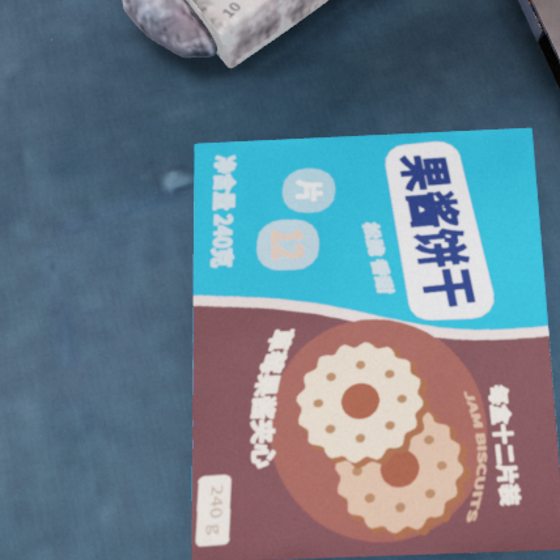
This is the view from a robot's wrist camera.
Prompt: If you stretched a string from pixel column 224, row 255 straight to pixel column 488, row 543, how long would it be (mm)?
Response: 145

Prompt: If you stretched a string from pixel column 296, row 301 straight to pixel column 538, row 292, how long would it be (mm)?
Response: 94

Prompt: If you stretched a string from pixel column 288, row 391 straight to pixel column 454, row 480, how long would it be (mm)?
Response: 69

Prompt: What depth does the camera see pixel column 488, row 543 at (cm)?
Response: 13.1

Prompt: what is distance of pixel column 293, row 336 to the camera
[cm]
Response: 16.6

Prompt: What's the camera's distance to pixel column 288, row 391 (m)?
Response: 0.160

